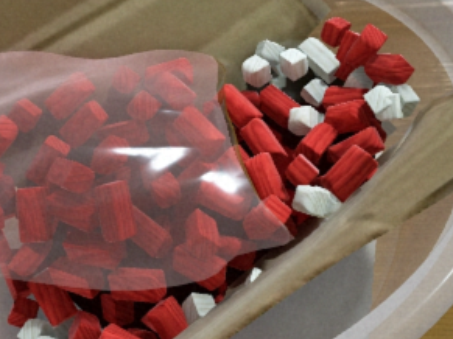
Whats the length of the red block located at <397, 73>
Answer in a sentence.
At its longest, the red block located at <397, 73> measures roughly 16 millimetres.
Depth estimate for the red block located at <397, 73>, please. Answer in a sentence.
Seen from the camera, the red block located at <397, 73> lies at a depth of 188 millimetres.
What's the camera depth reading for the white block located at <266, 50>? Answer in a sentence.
The camera is separated from the white block located at <266, 50> by 211 millimetres.
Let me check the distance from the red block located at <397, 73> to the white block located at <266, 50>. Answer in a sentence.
The 3D distance between the red block located at <397, 73> and the white block located at <266, 50> comes to 46 millimetres.
